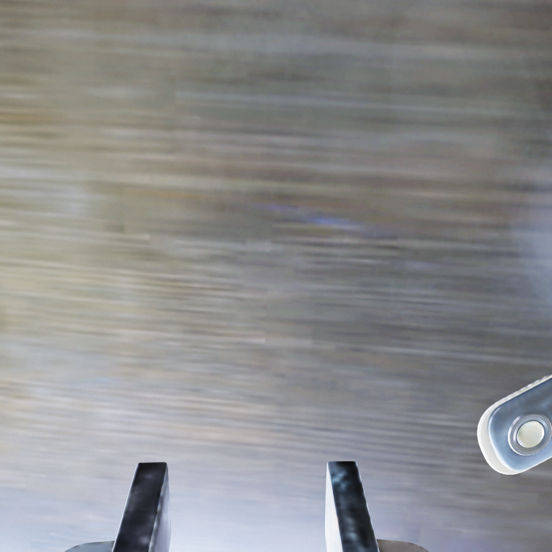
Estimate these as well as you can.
Input: Tell me whether the spot at pixel 293,464 is left or right of the end effector. Return JSON.
Output: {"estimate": "right"}
Input: how much do i slide the jaws over and up or down so they're lined up on the spot at pixel 33,181
In mm, please. Return JSON. Use signs: + is right and down.
Output: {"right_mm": -78, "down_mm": -66}
